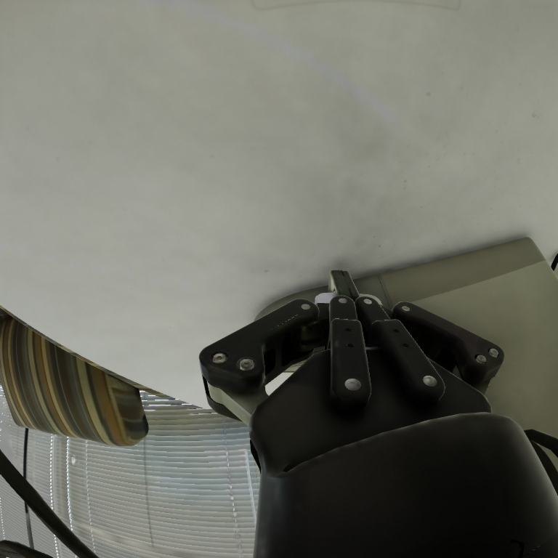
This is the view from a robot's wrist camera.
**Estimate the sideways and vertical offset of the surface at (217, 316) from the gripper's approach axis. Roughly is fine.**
left: 8 centimetres, down: 4 centimetres

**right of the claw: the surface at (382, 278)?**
yes

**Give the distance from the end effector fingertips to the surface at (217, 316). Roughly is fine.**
approximately 9 centimetres

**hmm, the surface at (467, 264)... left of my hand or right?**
right

